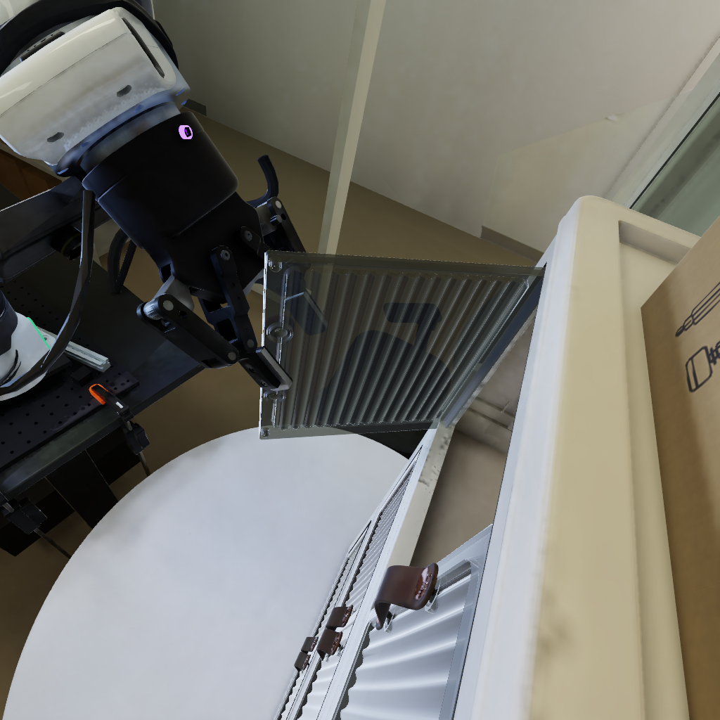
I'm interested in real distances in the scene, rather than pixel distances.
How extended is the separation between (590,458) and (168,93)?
9.81 inches

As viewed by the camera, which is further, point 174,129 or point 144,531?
point 144,531

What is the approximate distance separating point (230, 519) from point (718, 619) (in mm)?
893

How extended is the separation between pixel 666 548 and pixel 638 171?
1425mm

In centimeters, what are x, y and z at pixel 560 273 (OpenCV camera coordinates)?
(10.7, -4.6, 21.3)

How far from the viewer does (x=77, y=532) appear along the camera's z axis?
1.408 meters

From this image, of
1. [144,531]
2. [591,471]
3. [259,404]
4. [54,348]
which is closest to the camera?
[591,471]

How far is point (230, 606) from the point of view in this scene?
76.6cm

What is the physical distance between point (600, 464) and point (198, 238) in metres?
0.234

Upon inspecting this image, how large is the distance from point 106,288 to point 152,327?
863 millimetres

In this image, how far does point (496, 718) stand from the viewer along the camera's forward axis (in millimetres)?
87

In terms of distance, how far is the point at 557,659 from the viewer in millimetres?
89

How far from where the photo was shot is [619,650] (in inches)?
3.64

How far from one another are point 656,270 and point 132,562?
933mm

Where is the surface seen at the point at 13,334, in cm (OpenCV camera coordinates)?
(-55.8, -4.1, 64.5)

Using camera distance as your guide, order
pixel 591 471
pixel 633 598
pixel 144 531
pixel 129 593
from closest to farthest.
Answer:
pixel 633 598, pixel 591 471, pixel 129 593, pixel 144 531

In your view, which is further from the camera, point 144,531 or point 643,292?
point 144,531

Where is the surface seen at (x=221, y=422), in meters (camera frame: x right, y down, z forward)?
(-0.619, 0.277, 1.787)

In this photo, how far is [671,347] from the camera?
171 millimetres

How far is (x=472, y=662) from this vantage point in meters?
0.112

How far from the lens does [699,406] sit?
0.455 ft

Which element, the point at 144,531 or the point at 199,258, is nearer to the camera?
the point at 199,258

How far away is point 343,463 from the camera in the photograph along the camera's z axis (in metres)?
1.003
